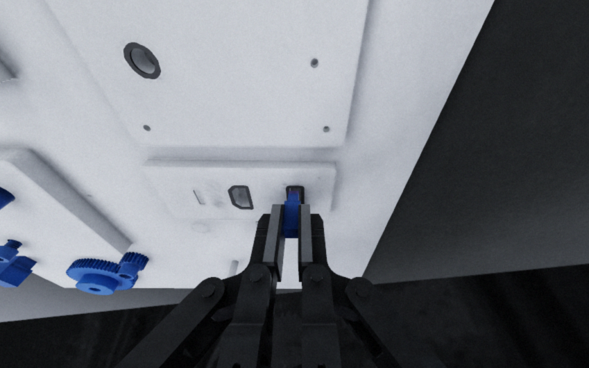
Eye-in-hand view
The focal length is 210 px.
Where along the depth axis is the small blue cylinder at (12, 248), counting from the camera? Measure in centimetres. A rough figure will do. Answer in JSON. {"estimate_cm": 18}
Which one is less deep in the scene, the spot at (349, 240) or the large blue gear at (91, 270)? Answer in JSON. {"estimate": "spot at (349, 240)"}
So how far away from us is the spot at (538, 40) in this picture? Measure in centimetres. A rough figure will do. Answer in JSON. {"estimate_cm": 9}
